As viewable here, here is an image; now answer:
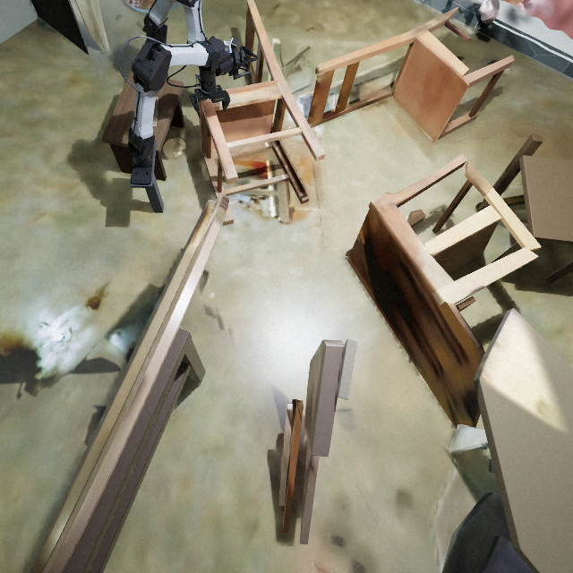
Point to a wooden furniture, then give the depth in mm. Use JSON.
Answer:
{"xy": [207, 211], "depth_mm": 1465}

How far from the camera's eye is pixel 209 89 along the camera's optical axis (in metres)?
1.69

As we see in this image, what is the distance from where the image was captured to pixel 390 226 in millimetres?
1592

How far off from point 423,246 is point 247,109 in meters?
1.02

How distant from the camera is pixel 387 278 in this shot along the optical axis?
1.79 metres

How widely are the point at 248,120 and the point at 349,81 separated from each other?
0.52 metres

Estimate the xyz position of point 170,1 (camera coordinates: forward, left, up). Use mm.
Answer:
(1700, 431, 1059)

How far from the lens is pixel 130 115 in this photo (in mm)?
1938

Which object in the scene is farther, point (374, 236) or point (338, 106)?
point (338, 106)

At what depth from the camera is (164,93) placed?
6.540ft

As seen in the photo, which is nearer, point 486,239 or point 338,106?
point 486,239

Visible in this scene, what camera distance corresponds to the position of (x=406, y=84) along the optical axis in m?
2.32

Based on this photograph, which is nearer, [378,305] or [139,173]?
[139,173]

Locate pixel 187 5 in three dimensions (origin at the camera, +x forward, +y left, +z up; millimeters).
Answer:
(1647, 356, 1010)

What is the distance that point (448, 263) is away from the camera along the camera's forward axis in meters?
1.88

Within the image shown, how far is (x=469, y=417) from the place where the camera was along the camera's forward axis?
1.70 m

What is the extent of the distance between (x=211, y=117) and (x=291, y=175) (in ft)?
1.59

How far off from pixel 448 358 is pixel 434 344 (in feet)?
0.23
